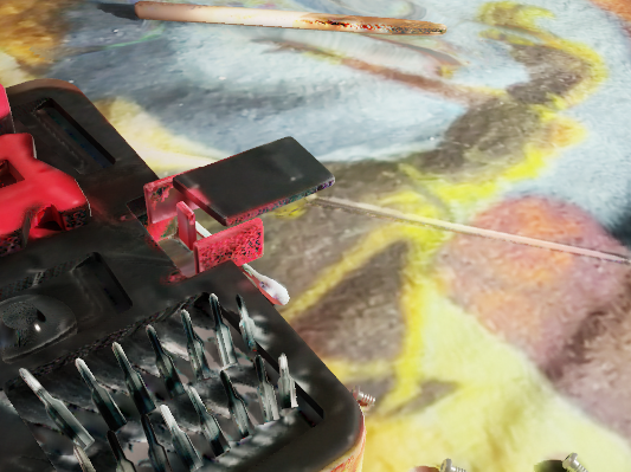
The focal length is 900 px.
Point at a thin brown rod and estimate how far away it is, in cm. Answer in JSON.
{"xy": [199, 11], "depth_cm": 34.9}
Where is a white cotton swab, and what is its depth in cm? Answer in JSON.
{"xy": [263, 285], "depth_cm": 25.7}
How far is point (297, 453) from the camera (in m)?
0.201
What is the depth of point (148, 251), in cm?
23.8
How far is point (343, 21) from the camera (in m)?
0.356
